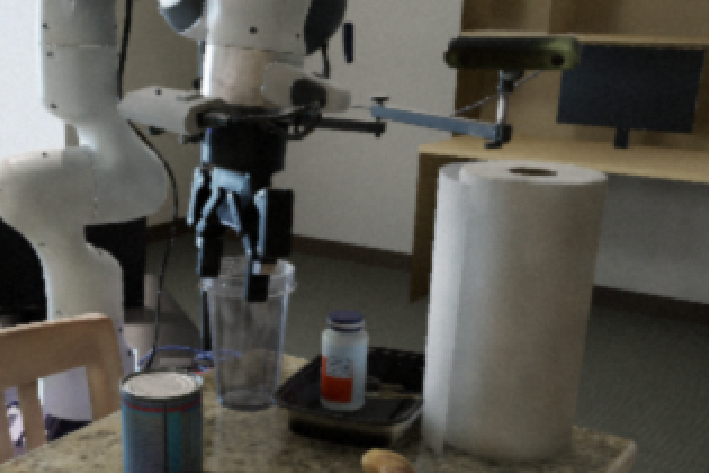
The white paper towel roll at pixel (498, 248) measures 16 cm across.
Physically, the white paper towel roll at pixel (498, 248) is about 30 cm in length.
